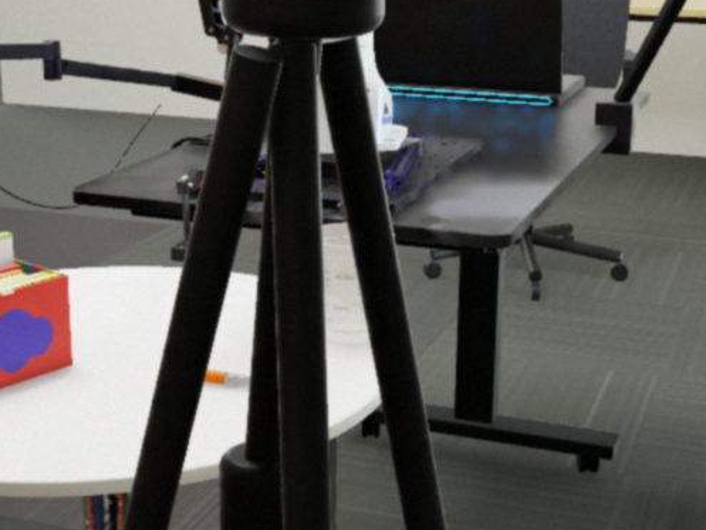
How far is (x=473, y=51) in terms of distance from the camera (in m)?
2.455

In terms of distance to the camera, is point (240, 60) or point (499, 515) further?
point (499, 515)

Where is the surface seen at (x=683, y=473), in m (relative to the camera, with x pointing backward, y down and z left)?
(-2.774, 0.443, -0.702)

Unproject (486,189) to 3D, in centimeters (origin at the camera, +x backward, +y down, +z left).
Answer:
(-178.7, -10.3, -18.2)

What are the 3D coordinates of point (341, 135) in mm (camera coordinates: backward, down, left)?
(-619, -61, 5)

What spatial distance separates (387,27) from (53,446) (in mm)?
1538

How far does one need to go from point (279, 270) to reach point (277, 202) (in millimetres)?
29

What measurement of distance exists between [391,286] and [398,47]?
1907 millimetres

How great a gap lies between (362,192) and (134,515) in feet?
0.626

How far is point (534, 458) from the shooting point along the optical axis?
9.322 feet

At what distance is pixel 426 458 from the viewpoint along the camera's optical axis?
67.8cm

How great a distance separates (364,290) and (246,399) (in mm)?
588

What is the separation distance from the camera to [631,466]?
9.202ft

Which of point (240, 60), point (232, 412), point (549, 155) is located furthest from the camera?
point (549, 155)

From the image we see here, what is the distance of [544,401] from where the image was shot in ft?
10.339

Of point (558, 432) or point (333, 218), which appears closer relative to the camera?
point (333, 218)

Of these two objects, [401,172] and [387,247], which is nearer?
[387,247]

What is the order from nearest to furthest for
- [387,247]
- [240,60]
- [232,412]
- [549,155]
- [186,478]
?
[240,60], [387,247], [186,478], [232,412], [549,155]

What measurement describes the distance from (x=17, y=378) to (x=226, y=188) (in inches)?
29.61

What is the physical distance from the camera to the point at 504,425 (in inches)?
109.46

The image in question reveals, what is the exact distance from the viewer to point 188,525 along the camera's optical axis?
2.535 metres

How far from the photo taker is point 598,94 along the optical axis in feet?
8.476

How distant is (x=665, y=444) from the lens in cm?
292.0
